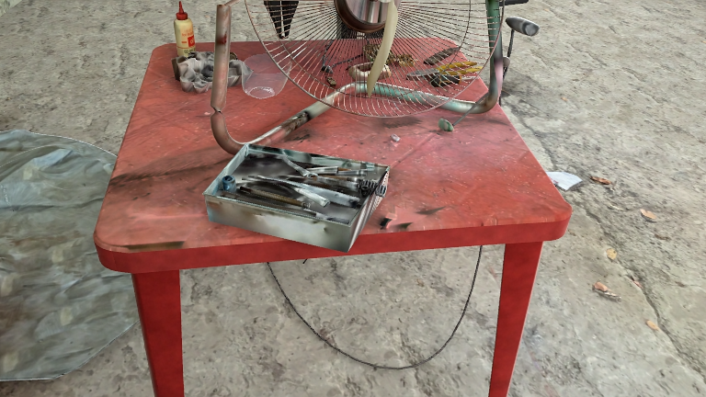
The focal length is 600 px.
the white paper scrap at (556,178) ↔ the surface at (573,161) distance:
18 cm
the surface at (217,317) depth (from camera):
155 cm
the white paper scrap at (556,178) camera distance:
211 cm
